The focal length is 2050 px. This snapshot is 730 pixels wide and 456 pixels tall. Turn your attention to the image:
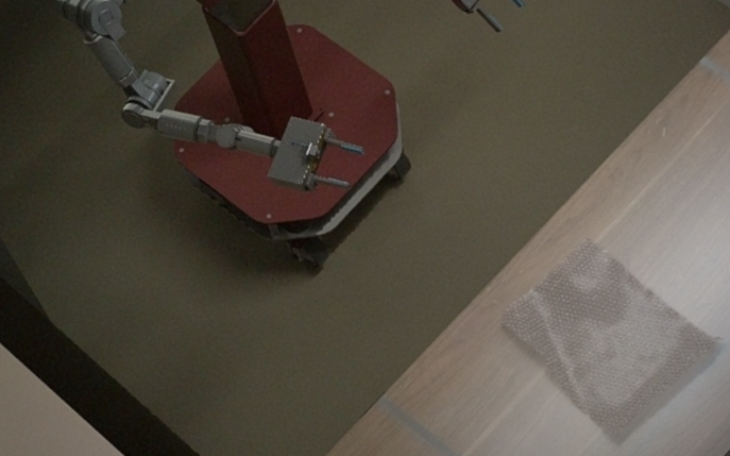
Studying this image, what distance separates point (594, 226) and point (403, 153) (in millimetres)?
1091

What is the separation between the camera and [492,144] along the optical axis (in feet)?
18.179

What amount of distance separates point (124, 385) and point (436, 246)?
894mm

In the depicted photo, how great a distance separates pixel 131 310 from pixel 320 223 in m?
0.595

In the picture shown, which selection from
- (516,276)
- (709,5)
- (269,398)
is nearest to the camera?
(516,276)

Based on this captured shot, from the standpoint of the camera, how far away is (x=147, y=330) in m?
5.427

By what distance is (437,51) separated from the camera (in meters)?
5.698

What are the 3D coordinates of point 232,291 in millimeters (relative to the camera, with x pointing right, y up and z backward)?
(-352, -169, -5445)

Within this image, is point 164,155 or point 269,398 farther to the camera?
point 164,155

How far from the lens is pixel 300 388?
17.358ft

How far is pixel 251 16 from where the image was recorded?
188.33 inches

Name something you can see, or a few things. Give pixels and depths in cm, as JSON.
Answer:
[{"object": "bubble wrap sheet", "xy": [587, 293], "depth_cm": 433.8}]

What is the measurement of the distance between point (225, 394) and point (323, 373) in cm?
25.9

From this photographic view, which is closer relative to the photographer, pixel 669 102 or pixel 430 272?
pixel 669 102

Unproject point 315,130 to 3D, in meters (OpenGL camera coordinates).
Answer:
(-0.106, 0.208, -4.367)

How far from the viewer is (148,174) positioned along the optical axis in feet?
18.517

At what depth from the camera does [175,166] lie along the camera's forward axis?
564.4 cm

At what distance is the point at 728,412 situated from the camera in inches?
165.25
